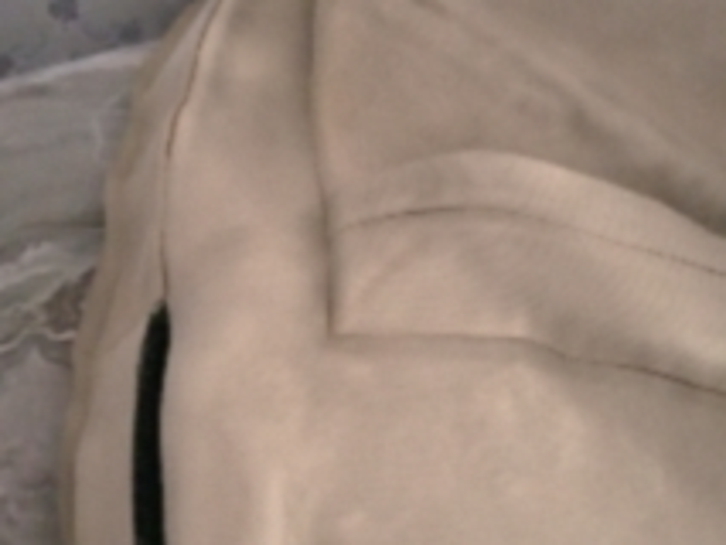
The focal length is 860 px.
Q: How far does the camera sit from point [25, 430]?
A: 0.187 m
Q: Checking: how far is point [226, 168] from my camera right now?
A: 0.204 m
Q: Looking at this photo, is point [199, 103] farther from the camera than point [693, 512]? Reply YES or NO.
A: YES
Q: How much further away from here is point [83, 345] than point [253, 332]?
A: 0.042 m
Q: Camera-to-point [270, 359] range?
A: 0.158 m
